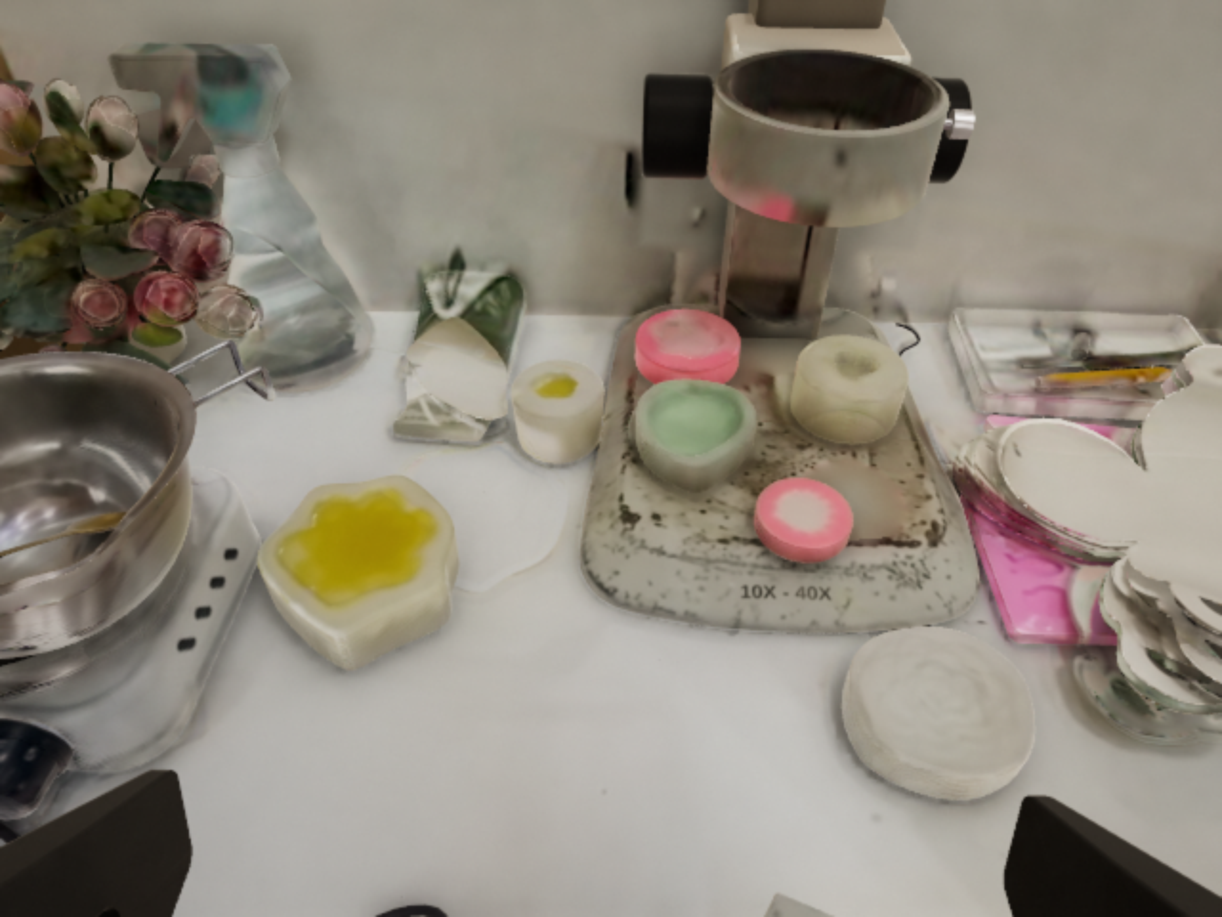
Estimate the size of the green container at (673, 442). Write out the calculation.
Real size ≈ 5.9 cm
Edges: (636, 436), (754, 436)
Apparent size = 754 − 636 = 118 px
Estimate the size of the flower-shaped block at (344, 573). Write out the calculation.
Real size ≈ 8.5 cm
Edges: (277, 607), (452, 520)
Apparent size = √((452 − 277)² + (607 − 520)²) = 195 px
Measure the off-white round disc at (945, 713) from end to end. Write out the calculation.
Real size ≈ 7.4 cm
Edges: (842, 713), (1034, 713)
Apparent size = 1034 − 842 = 192 px
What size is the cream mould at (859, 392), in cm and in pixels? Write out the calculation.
Real size ≈ 5.6 cm
Edges: (794, 374), (901, 404)
Apparent size = √((901 − 794)² + (404 − 374)²) = 111 px
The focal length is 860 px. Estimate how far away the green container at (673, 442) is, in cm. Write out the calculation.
Depth = focal length × real size ÷ apparent size = 860 × 5.9 ÷ 118 = 43.0 cm
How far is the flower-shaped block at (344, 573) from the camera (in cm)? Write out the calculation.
Depth = focal length × real size ÷ apparent size = 860 × 8.5 ÷ 195 = 37.5 cm
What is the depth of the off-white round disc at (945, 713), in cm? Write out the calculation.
Depth = focal length × real size ÷ apparent size = 860 × 7.4 ÷ 192 = 33.1 cm
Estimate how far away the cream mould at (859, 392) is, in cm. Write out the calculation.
Depth = focal length × real size ÷ apparent size = 860 × 5.6 ÷ 111 = 43.4 cm
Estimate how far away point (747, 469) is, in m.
0.44
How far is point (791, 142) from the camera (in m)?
0.31
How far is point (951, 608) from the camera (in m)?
0.40
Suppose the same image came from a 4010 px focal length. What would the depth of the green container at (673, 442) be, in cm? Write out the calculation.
Depth = focal length × real size ÷ apparent size = 4010 × 5.9 ÷ 118 = 200.5 cm
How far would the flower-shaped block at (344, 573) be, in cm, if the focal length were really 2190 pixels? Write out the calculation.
Depth = focal length × real size ÷ apparent size = 2190 × 8.5 ÷ 195 = 95.5 cm
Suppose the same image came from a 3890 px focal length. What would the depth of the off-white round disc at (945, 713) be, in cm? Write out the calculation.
Depth = focal length × real size ÷ apparent size = 3890 × 7.4 ÷ 192 = 149.9 cm
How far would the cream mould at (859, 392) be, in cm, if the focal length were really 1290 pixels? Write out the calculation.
Depth = focal length × real size ÷ apparent size = 1290 × 5.6 ÷ 111 = 65.1 cm
